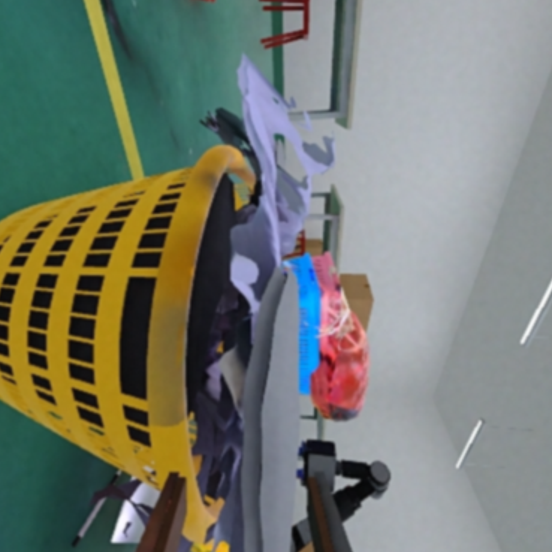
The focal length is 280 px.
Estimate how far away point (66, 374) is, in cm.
22.6
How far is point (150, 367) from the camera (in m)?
0.18
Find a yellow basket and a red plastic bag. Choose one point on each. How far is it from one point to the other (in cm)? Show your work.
Yellow basket: at (160, 397), depth ≈ 17.6 cm
Red plastic bag: at (335, 373), depth ≈ 91.7 cm
Difference across the image ≈ 43.3 cm
Depth difference = 91.7 - 17.6 = 74.1 cm
Straight-line distance = sqrt(difference across the image^2 + depth difference^2) = sqrt(43.3^2 + 74.1^2) = 85.8 cm
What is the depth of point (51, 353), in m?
0.23
